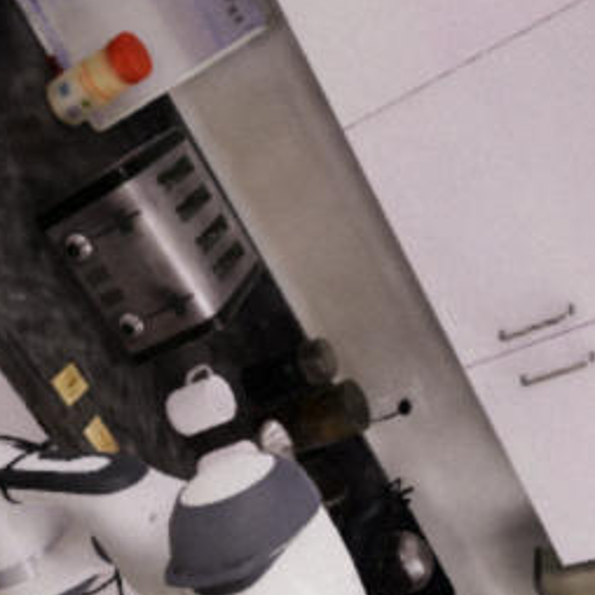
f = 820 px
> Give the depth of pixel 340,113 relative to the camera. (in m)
1.2 meters
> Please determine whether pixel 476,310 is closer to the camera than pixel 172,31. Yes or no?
yes
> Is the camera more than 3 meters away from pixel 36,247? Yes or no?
no
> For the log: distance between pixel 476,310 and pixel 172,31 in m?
0.7 meters
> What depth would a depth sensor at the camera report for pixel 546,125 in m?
1.1 meters
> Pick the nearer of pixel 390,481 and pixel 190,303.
pixel 190,303
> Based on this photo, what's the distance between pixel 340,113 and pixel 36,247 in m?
0.5 meters
